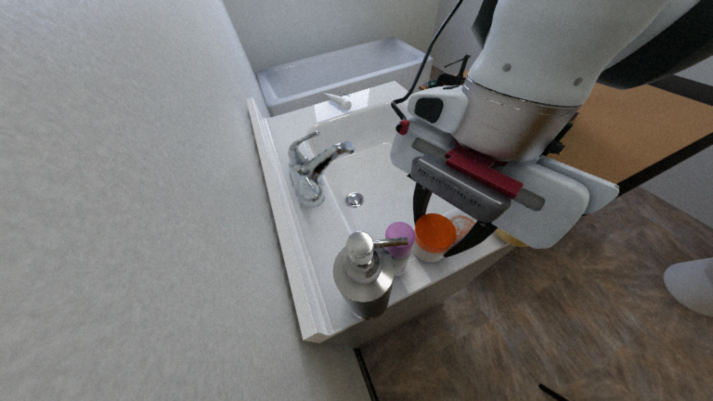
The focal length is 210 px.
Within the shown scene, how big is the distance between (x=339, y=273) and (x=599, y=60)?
0.819 feet

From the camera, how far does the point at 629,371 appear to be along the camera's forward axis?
867mm

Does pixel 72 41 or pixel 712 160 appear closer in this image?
pixel 72 41

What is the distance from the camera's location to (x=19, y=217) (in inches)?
2.38

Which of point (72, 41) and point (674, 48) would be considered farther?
point (674, 48)

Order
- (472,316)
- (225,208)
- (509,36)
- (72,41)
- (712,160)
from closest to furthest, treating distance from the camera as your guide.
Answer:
(72,41), (509,36), (225,208), (472,316), (712,160)

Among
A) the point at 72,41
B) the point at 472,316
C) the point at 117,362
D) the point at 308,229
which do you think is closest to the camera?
the point at 117,362

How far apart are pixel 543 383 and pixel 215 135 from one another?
1.403 metres

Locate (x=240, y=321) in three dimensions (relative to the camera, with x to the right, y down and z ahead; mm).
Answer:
(-82, 86, 149)

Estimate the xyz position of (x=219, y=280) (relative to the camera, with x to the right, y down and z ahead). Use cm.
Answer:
(-9.4, 5.5, 14.3)

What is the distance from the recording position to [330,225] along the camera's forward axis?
40.6 centimetres

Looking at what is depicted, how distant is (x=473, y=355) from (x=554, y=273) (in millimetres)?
636

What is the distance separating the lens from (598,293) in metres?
1.040

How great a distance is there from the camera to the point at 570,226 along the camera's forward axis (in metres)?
0.182

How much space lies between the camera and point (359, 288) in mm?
204

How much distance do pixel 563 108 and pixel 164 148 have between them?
10.88 inches

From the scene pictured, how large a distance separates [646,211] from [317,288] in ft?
6.773

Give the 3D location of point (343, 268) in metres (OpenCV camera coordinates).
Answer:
(-0.014, 0.071, 0.217)

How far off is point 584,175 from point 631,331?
144.3 centimetres

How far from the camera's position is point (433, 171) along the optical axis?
7.28 inches

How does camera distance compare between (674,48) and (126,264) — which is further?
(674,48)

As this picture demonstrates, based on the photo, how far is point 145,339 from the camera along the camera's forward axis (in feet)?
0.265

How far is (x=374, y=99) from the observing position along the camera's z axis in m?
0.664
